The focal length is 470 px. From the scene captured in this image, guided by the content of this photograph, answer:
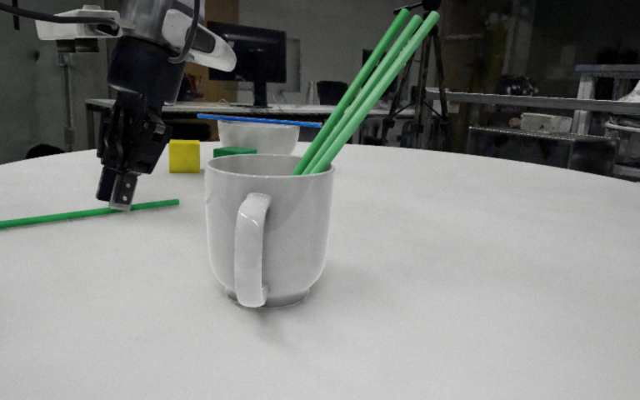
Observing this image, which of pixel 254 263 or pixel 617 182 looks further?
pixel 617 182

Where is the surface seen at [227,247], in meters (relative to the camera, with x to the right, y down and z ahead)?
(-0.060, 0.031, 0.304)

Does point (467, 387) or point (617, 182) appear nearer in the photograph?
point (467, 387)

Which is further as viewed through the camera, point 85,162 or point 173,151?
point 85,162

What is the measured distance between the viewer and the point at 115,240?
442 millimetres

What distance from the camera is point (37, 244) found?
420 mm

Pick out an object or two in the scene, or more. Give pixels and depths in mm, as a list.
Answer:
- yellow cube (187,160): 774 mm
- green straw (59,217): 485 mm
- blue straw (298,124): 839 mm
- white mug (262,267): 301 mm

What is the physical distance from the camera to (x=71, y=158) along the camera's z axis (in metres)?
0.86

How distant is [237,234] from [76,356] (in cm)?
11.0

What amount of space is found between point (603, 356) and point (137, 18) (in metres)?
0.49

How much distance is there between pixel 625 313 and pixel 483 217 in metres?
0.26

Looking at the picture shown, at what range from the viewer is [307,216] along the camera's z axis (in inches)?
11.86

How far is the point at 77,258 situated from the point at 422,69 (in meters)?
1.64

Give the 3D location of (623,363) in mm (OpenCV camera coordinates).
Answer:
(182, 98, 280)

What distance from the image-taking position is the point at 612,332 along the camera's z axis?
317 mm

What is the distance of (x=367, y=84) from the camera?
35.6cm

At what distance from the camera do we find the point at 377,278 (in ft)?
1.27

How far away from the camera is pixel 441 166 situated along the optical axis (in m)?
1.02
